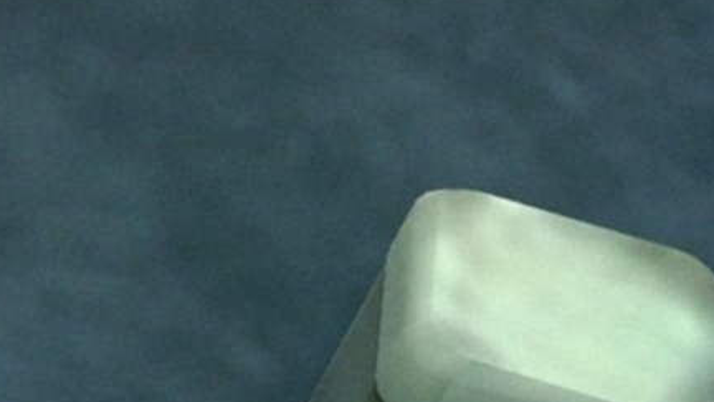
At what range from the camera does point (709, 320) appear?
1.704 ft

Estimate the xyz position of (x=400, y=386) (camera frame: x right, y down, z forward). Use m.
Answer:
(0.004, 0.016, 0.505)

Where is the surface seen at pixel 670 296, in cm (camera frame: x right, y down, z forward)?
(2.8, 0.9, 52.0)

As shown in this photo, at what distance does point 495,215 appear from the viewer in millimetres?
518

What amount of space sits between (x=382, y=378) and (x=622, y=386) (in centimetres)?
2.1

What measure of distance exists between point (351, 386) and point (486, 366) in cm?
2.0

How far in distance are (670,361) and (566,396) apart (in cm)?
1.3

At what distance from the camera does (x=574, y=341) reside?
51.0 cm

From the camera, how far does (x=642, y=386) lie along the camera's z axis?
50.9 cm

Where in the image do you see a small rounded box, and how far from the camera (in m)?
[471,376], 0.503 m

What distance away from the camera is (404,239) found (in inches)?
20.35

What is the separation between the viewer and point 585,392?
0.506m

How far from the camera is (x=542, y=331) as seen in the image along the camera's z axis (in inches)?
20.05

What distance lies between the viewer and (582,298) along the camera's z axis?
20.26 inches

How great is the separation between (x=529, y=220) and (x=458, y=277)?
0.013 m
